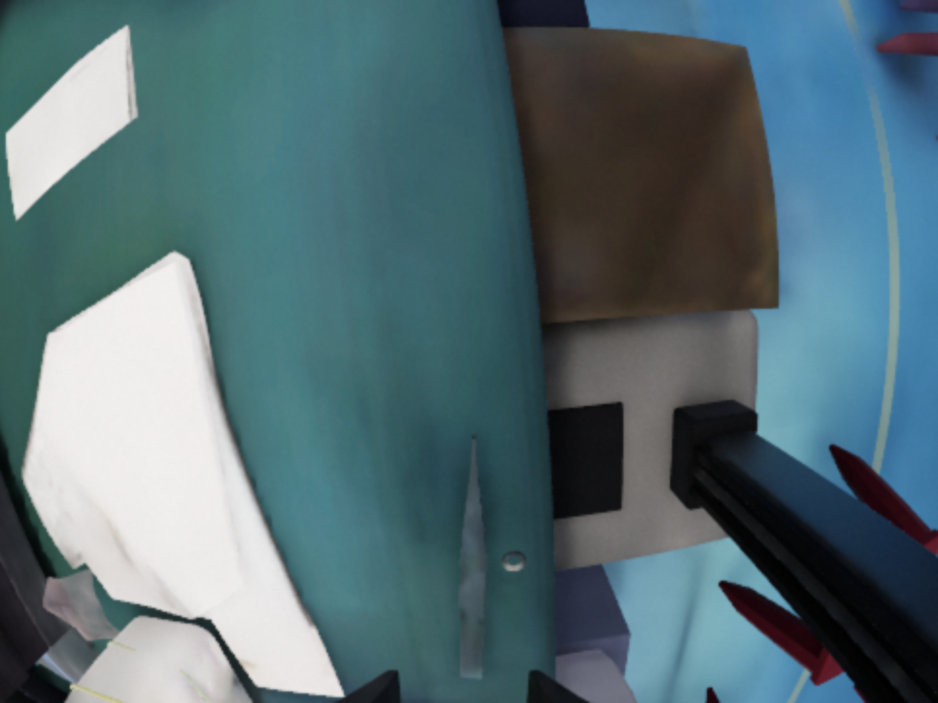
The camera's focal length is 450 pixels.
(1) What is the distance that the fingertips are from the small white paper slip?
Solution: approx. 26.9 centimetres
(2) How far must the arm move sideways so the gripper is aligned with the white cloth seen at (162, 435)?
Solution: 11.4 centimetres left
(3) Wrist camera view: which way, up or down, to aim the gripper at the grey tweezers?
Solution: up
(4) What is the Euclidean distance from the gripper fingertips to point (259, 599)?
Solution: approx. 10.6 centimetres
(5) For a student exercise: find the displacement, in the gripper frame, from the fingertips to point (845, 626).
Solution: 34.8 centimetres right, then 13.9 centimetres down, then 16.7 centimetres forward
(6) Calculate the end-effector-frame translation, excluding approach, that aligns the gripper with point (568, 156).
Solution: 9.1 centimetres right, then 29.2 centimetres up
(7) How far in front of the end effector tip, along its axis, is the grey tweezers?
Solution: approx. 4.8 centimetres
(8) The white cloth — depth?
Solution: approx. 14.2 centimetres
